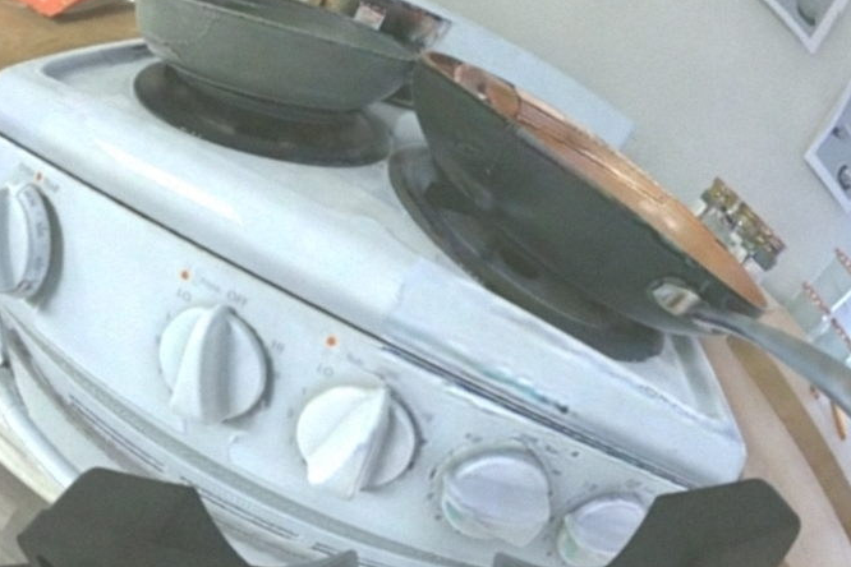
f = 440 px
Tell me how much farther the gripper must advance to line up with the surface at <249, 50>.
approximately 99 millimeters

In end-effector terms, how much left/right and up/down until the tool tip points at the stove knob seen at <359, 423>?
left: 26 millimeters / up: 37 millimeters

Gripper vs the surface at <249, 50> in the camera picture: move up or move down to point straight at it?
up

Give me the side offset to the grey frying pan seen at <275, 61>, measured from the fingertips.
left: 76 millimeters

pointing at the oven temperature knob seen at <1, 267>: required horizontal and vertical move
left: 201 millimeters / up: 105 millimeters

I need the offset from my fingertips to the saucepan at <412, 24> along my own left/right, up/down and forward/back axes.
left: 18 millimeters / up: 279 millimeters / forward: 323 millimeters

